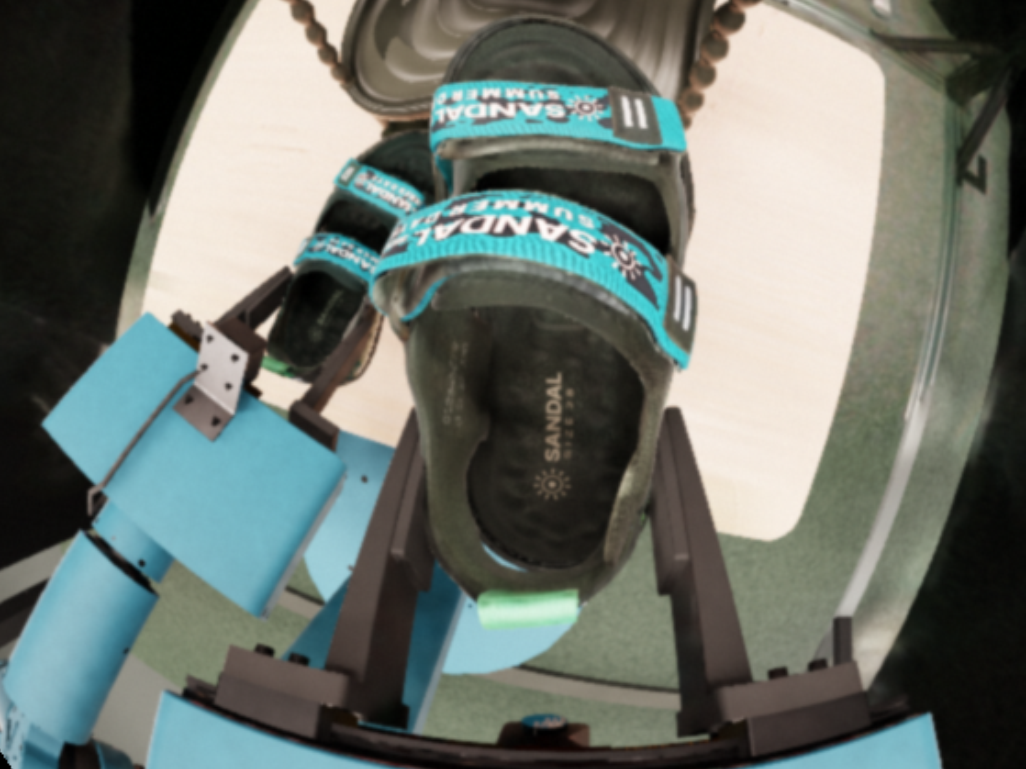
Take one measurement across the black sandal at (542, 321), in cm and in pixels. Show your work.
Actual size: about 6.3 cm
Edge pixels: (389, 324), (697, 318)
Size in the image = sqrt((697 - 389)^2 + (324 - 318)^2) = 308 px
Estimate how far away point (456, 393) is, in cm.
12.2
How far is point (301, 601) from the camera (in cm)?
102.1
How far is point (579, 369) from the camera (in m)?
0.145
